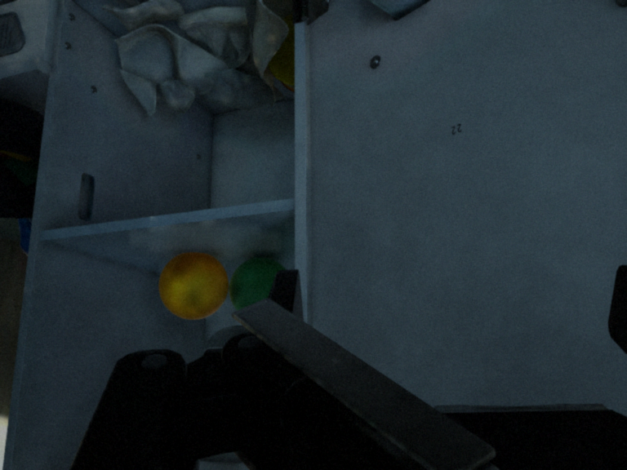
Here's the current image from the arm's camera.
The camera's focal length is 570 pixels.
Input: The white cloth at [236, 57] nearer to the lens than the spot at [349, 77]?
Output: Nope.
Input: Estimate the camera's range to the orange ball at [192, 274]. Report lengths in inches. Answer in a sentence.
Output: The distance from the camera to the orange ball at [192, 274] is 20.1 in.
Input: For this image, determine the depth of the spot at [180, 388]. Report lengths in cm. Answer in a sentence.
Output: From the lens, the spot at [180, 388] is about 10.8 cm away.
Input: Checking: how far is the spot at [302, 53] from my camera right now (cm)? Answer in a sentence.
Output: The distance between the lens and the spot at [302, 53] is 42.8 cm.
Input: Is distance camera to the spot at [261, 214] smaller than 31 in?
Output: Yep.
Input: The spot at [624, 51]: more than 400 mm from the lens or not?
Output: Nope.
